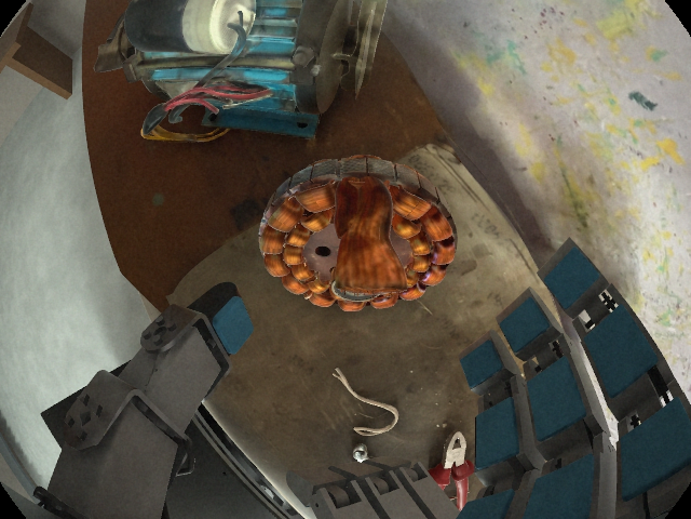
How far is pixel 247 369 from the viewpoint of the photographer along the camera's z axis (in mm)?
242

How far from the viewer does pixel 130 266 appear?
9.46 inches

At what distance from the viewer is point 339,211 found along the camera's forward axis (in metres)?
0.12

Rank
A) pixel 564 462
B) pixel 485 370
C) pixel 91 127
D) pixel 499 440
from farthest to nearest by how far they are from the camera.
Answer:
pixel 91 127, pixel 485 370, pixel 499 440, pixel 564 462

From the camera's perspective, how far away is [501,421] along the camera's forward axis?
0.10m

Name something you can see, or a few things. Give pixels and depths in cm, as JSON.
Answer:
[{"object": "teal electric motor", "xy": [295, 70], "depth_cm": 13.5}]

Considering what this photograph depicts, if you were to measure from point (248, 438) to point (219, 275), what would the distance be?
175mm

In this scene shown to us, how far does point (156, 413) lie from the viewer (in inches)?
2.75

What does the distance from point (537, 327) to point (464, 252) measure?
0.14 meters

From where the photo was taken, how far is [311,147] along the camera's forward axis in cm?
24.7

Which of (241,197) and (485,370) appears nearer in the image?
(485,370)

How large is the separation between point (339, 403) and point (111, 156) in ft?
1.22

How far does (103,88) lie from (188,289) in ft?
1.03

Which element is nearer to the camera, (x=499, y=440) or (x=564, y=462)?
(x=564, y=462)

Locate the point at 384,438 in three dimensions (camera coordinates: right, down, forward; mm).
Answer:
(42, 189, 256)

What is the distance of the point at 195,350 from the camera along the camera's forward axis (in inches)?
3.73

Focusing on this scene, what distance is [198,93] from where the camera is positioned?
0.14 meters

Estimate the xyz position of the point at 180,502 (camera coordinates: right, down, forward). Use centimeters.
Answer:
(-35.1, 51.7, 37.1)
